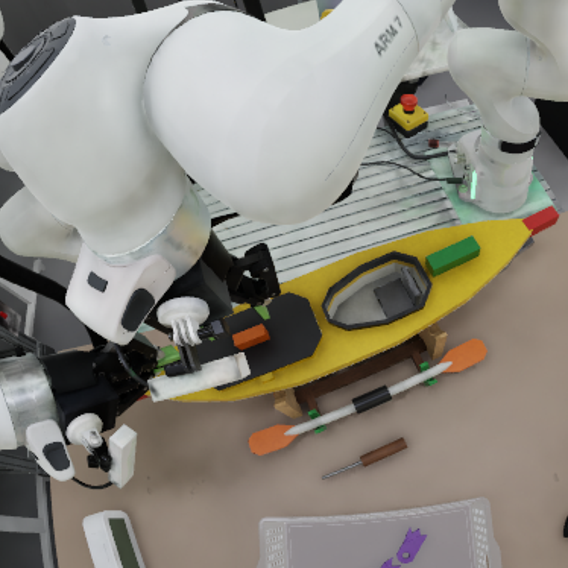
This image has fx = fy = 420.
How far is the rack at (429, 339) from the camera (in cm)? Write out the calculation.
Real span ≈ 24.0 cm
Edge pixels: (280, 411), (446, 339)
Span in the image = √((446 − 280)² + (411 − 339)²) = 181 px
Depth = focal length × real span / span in the image = 420 × 24.0 / 181 = 55.7 cm
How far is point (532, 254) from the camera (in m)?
0.655
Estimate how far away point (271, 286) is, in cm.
39.7
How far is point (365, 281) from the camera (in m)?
0.576
